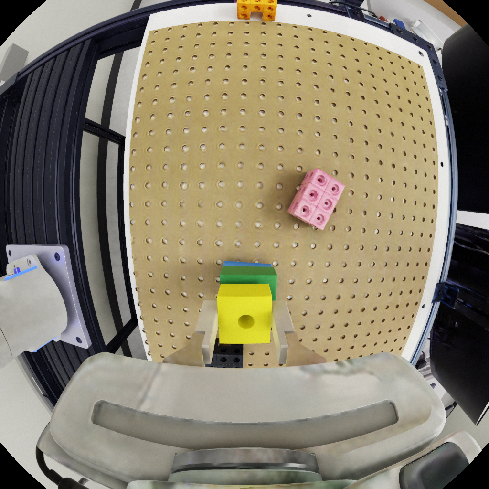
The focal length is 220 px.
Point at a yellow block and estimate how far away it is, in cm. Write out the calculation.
Pixel: (254, 318)
Edge pixels: (217, 313), (271, 313)
Size in the image = 271 - 217 = 54 px
Physical size ≈ 4.8 cm
Depth = focal length · physical size / size in the image = 220 · 4.8 / 54 = 19.6 cm
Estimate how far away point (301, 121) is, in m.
0.250
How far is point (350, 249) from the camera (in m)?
0.283
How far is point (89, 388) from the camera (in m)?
0.074
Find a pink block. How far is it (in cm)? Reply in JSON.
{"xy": [325, 188], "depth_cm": 22.9}
